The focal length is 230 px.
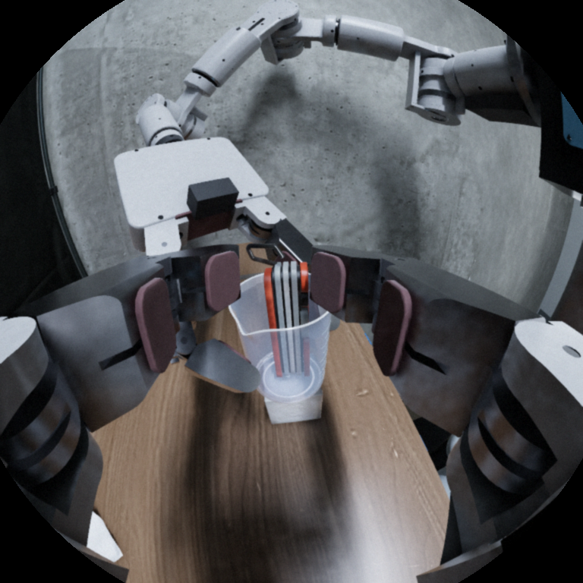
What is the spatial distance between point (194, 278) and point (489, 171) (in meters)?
1.18

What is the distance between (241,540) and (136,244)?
28.4cm

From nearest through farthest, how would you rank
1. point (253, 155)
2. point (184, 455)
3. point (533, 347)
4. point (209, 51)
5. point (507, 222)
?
point (533, 347) < point (184, 455) < point (209, 51) < point (253, 155) < point (507, 222)

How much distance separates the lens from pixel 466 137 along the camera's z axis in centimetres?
56.6

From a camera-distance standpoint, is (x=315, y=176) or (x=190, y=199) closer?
(x=190, y=199)

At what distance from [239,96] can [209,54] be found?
0.25m

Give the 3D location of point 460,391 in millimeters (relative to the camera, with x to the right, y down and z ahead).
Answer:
(42, 25, 43)

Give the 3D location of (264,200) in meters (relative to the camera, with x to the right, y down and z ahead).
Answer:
(-0.029, -0.097, 0.233)

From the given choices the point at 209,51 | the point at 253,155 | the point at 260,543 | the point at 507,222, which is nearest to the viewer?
the point at 260,543

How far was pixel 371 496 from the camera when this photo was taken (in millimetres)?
141

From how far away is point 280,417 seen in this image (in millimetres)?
210

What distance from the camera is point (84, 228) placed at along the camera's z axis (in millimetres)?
534

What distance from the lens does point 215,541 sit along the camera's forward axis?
0.11 meters

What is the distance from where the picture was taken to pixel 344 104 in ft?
1.64

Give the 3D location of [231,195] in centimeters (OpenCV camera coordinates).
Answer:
(-5.2, -8.4, 18.7)

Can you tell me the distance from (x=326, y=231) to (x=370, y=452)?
0.63 meters

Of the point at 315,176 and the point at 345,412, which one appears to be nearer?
the point at 345,412

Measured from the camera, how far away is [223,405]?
23.7 cm

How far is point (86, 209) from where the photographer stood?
506 millimetres

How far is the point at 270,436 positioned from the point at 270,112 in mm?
693

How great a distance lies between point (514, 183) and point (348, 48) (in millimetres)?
1089

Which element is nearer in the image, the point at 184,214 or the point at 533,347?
the point at 533,347

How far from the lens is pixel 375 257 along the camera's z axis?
0.10 m
